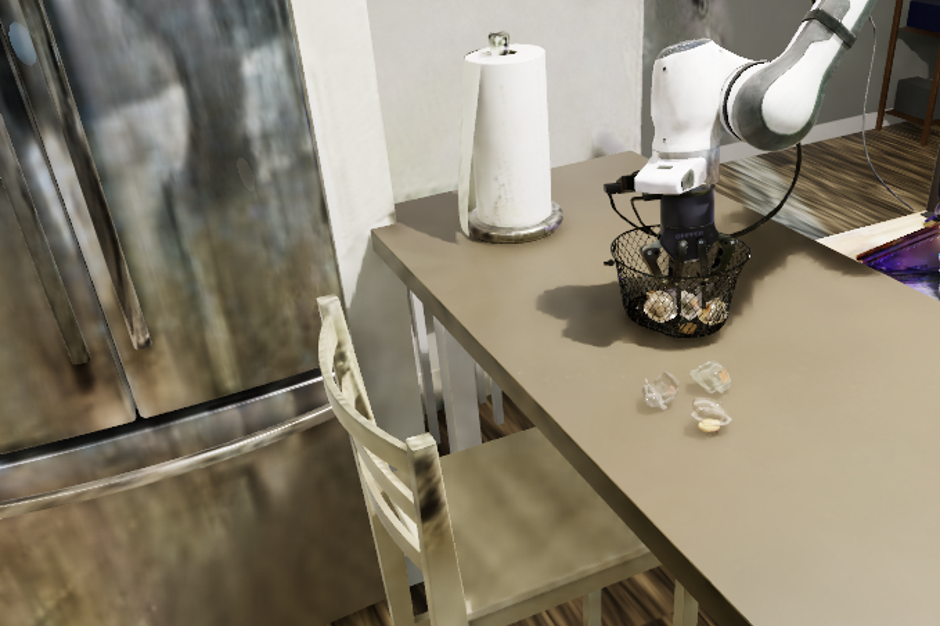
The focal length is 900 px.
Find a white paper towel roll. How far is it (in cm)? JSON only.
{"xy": [503, 186], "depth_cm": 155.2}
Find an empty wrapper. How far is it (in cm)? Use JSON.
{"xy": [655, 396], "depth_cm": 112.0}
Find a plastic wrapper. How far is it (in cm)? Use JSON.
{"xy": [713, 370], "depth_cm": 115.0}
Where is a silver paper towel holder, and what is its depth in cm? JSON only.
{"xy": [478, 231], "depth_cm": 159.6}
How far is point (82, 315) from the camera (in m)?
1.455
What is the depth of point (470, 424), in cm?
201.7
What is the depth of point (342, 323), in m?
1.378
